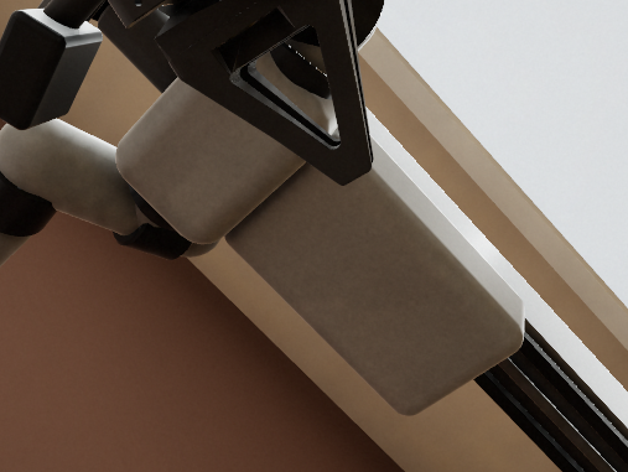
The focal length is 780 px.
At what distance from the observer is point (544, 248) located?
1824mm

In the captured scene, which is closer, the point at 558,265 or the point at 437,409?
the point at 558,265

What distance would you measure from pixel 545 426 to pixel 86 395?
3.500 ft

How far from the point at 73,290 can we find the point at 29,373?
0.26 meters

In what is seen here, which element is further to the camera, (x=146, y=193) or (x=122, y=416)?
(x=122, y=416)

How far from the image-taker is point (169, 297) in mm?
2026

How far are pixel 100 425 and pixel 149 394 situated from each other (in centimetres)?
16.2

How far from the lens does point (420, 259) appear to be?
732 millimetres

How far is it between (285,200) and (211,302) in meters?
1.43

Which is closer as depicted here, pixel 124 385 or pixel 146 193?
pixel 146 193

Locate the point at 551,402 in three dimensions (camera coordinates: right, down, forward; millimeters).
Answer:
(281, 196, 912)

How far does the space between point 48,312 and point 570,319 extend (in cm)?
124.3

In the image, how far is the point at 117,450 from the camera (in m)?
1.64

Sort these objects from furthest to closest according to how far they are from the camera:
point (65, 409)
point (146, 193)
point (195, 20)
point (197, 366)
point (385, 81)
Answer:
point (197, 366) → point (385, 81) → point (65, 409) → point (146, 193) → point (195, 20)

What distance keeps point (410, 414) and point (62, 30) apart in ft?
2.00

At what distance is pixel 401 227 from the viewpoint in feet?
2.38

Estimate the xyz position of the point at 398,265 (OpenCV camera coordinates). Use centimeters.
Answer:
(8.0, 2.8, 74.1)

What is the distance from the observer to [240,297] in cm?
218.2

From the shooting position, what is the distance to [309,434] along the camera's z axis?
6.875 feet

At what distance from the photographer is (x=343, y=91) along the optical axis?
0.954ft

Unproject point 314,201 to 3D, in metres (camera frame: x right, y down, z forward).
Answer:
(0.000, -0.032, 0.735)

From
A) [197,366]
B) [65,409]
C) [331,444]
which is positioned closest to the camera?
[65,409]

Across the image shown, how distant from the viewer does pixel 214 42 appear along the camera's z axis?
0.28 meters
